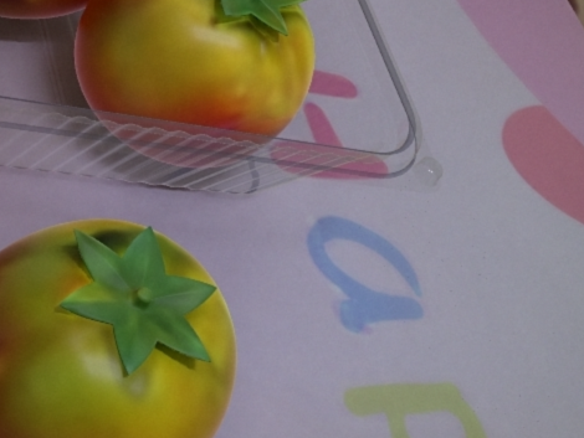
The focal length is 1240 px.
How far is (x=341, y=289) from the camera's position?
41.4cm

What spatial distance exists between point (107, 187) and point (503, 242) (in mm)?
169

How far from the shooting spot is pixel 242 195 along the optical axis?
1.364 feet

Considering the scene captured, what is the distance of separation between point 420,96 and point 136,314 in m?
0.256

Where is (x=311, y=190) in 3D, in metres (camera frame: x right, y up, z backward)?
(0.007, 0.010, -0.437)

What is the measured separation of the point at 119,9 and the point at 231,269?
3.47 inches

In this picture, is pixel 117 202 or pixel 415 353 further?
pixel 415 353

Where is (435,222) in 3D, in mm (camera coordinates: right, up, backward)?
(53, -1, -464)

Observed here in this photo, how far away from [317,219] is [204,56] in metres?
0.089

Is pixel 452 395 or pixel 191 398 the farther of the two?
pixel 452 395

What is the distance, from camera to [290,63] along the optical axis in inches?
14.88

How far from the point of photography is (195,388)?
11.21 inches

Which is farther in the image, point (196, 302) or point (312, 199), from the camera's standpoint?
point (312, 199)

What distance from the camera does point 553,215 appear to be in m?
0.510

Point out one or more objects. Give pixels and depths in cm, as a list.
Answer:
- red yellow tomato (96, 335): 27.2 cm

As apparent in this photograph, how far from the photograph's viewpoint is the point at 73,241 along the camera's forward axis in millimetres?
290

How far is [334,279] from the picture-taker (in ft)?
1.362

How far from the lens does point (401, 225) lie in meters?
0.452
